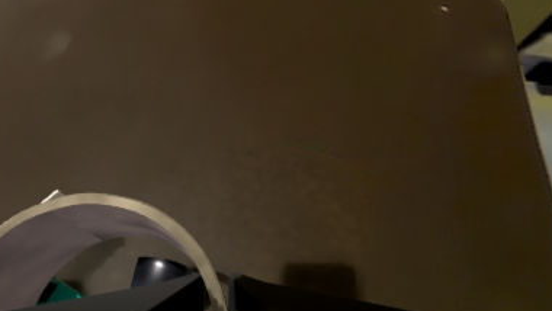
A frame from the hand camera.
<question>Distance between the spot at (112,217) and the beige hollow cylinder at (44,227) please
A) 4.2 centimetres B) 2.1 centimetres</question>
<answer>B</answer>
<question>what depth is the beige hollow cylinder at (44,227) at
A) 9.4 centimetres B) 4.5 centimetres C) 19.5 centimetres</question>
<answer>A</answer>
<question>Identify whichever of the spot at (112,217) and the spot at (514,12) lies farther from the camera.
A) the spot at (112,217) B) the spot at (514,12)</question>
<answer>B</answer>
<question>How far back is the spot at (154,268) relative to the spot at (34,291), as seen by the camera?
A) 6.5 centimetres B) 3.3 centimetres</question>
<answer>B</answer>
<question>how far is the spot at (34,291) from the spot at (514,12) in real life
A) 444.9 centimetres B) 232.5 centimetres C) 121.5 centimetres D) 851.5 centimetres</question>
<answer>C</answer>
